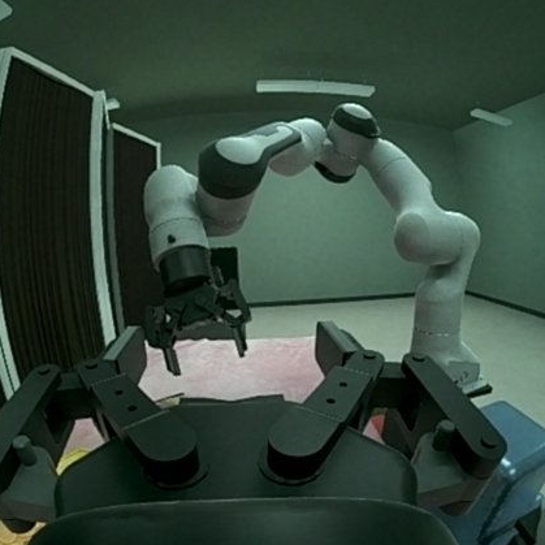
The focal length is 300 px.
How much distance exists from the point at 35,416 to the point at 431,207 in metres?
0.619

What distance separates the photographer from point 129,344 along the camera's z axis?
113 mm

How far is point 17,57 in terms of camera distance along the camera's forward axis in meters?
0.542

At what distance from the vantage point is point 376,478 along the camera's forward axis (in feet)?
0.166

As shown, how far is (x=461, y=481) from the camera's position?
0.051 meters

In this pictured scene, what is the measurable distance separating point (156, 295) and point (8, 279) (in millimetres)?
1243

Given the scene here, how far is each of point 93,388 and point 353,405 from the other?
70 millimetres

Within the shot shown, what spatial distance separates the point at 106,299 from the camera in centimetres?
111.0

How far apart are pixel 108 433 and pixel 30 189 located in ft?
3.422

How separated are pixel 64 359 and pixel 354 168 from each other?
1.133m

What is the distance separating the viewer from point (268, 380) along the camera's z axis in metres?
0.705

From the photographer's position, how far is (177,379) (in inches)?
27.82

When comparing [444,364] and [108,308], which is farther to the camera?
[108,308]

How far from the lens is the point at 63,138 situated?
0.857m

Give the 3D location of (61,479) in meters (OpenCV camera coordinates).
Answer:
(-0.044, 0.045, 0.042)

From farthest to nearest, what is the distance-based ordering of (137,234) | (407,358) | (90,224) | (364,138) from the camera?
(137,234) → (90,224) → (364,138) → (407,358)

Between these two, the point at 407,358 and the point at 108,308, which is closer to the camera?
the point at 407,358

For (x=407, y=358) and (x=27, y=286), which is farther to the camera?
(x=27, y=286)

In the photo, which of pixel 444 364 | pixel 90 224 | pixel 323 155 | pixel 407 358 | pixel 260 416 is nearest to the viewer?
pixel 260 416

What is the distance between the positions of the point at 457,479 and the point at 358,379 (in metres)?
0.041

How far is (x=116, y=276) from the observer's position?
1.475 m

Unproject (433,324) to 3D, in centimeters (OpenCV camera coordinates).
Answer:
(33.1, 10.1, 54.9)

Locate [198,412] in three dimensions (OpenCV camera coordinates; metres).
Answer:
(-0.019, 0.038, 0.073)
